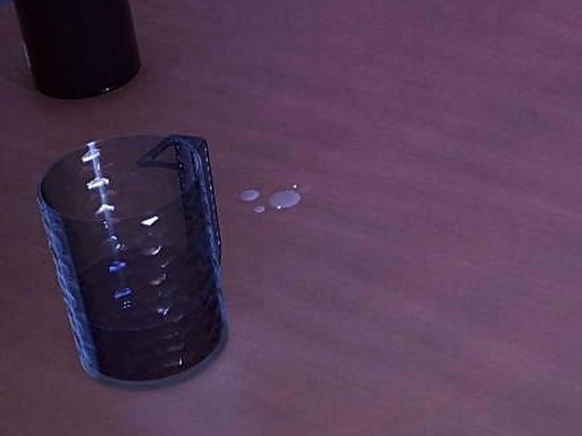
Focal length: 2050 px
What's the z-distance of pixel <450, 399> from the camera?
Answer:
0.919 m
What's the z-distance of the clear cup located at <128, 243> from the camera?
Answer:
0.907 m
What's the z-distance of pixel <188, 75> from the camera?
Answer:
1.209 m
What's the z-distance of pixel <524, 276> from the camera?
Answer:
0.991 m
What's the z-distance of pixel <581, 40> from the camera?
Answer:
1.181 m
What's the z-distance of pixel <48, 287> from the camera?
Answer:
1.040 m
